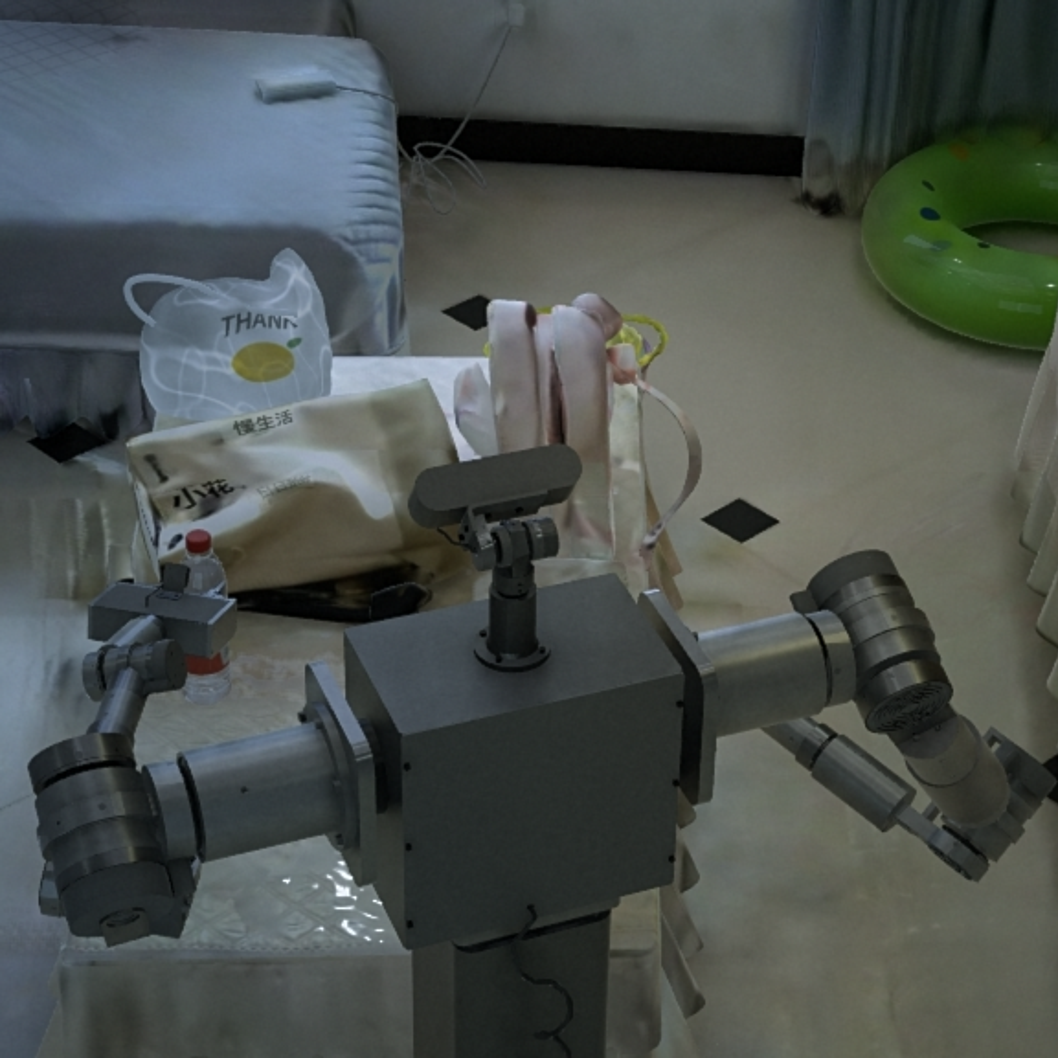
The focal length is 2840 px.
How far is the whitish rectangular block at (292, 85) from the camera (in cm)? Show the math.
True span ≈ 13.8 cm
Opposite edges: (257, 90), (335, 81)
Apparent span = sqrt((335 - 257)^2 + (90 - 81)^2) = 79 px
Depth = focal length * true span / apparent span = 2840 * 13.8 / 79 = 496.1 cm
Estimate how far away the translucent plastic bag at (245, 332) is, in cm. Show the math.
True span ≈ 26.6 cm
Opposite edges: (140, 354), (325, 317)
Apparent span = sqrt((325 - 140)^2 + (354 - 317)^2) = 189 px
Depth = focal length * true span / apparent span = 2840 * 26.6 / 189 = 399.7 cm
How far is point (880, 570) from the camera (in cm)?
279.6
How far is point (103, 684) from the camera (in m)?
3.102
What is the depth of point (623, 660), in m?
2.598
